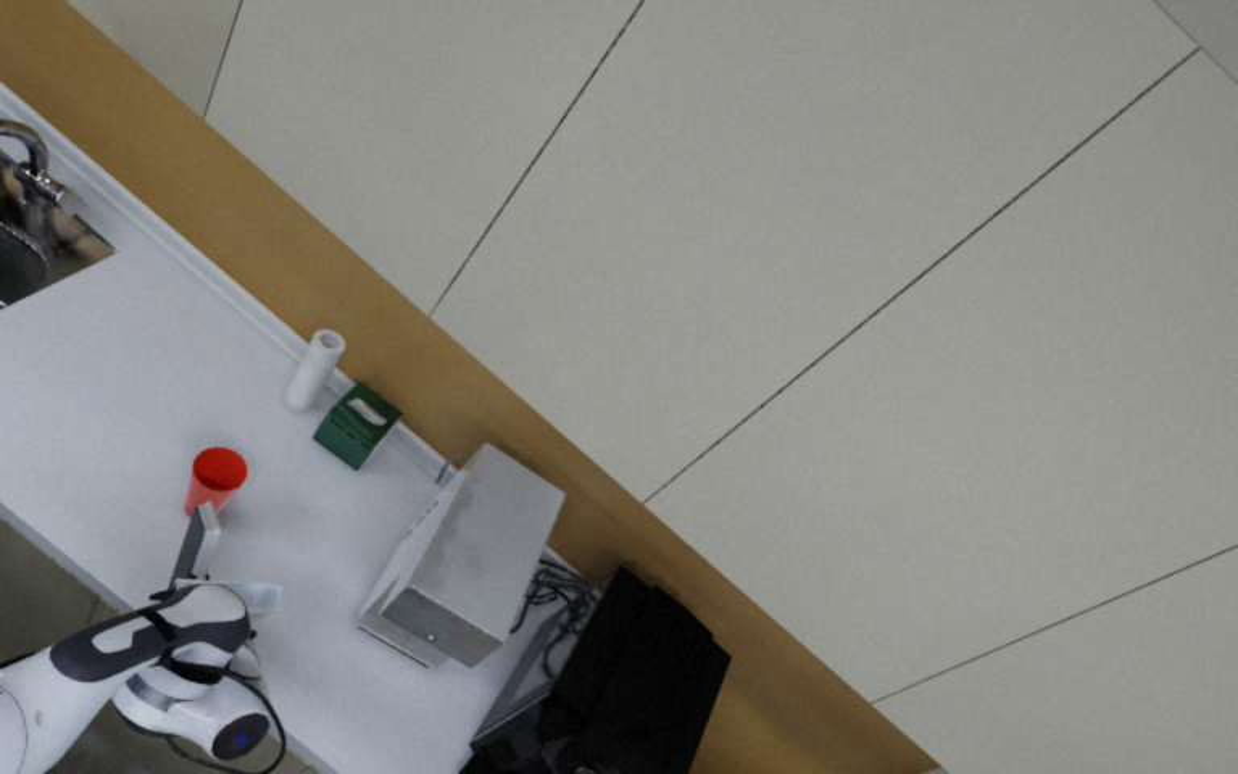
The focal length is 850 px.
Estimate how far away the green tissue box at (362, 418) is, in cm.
175.7
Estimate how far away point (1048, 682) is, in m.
1.127
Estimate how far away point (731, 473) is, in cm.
114.8
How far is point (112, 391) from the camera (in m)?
1.586
